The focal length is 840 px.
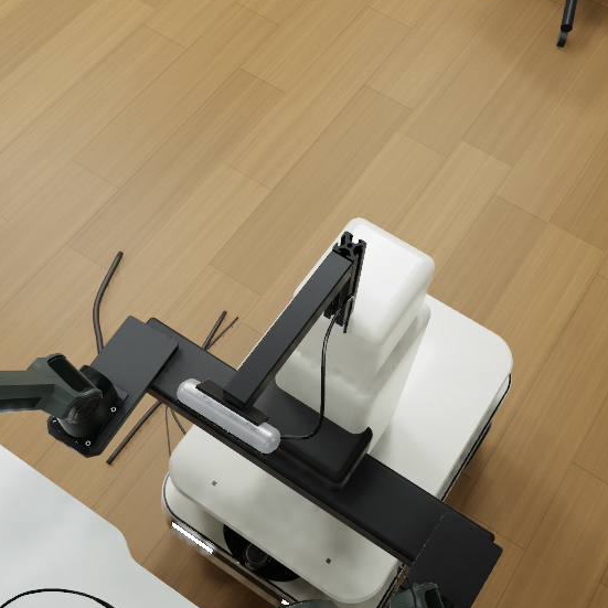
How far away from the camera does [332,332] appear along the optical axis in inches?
44.16

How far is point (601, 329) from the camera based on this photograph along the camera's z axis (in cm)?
238.0

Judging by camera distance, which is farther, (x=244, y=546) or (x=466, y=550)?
(x=244, y=546)

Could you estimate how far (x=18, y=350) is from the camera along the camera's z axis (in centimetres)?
227.1

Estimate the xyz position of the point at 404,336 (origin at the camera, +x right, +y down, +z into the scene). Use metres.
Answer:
(0.150, 0.048, 1.249)

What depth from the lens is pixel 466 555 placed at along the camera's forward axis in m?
1.268

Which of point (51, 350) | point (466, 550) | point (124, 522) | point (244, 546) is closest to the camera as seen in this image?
point (466, 550)

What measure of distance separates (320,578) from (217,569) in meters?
0.573

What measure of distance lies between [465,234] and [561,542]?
0.930 metres

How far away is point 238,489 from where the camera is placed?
158.6 cm

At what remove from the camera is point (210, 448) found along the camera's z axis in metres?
1.622

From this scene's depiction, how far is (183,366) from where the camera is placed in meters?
1.427

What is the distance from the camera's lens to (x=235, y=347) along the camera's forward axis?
230.4cm

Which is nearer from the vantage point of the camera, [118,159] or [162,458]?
[162,458]

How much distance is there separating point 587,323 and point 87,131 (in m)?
1.619

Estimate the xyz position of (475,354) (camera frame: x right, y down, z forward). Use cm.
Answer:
(35.7, 10.6, 174.5)

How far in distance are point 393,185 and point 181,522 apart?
4.319 feet

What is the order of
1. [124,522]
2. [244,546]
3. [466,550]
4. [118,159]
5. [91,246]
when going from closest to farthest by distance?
1. [466,550]
2. [244,546]
3. [124,522]
4. [91,246]
5. [118,159]

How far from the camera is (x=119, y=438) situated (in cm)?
216.3

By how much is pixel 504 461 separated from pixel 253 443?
4.765 feet

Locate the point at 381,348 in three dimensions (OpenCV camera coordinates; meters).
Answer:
(0.102, 0.058, 1.107)

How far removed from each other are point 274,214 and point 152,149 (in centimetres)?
44.4

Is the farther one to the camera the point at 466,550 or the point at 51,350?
the point at 51,350
